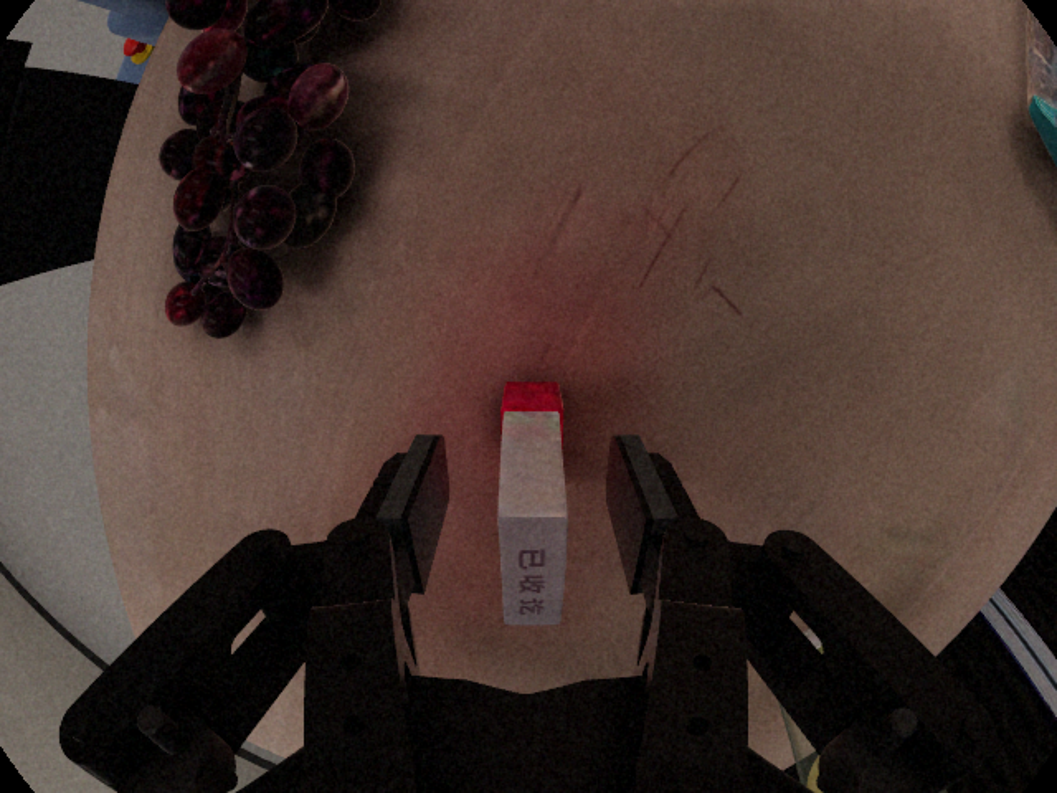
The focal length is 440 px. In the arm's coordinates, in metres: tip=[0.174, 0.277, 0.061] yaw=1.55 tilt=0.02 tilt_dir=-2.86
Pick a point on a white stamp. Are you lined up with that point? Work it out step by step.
White stamp: at (532, 403)
Going straight down, the gripper lands at: (527, 451)
Error right in the image ~ 0.002 m
Error up in the image ~ 0.014 m
Image right, in the arm's axes = (cos(yaw), sin(yaw)) = (cos(1.55), sin(1.55)) = (0.021, 1.000)
Image up, in the arm's axes = (-sin(yaw), cos(yaw)) = (-1.000, 0.021)
Move = error right * image right + error up * image up = 0.002 * (0.021, 1.000) + 0.014 * (-1.000, 0.021) = (-0.014, 0.002) m
Goal = tip + move = (0.174, 0.277) + (-0.014, 0.002) = (0.160, 0.279) m
Length of the move = sqrt((-0.014)**2 + 0.002**2) = 0.014 m
Lined up (within 0.02 m)? 0.014 < 0.02, so yes
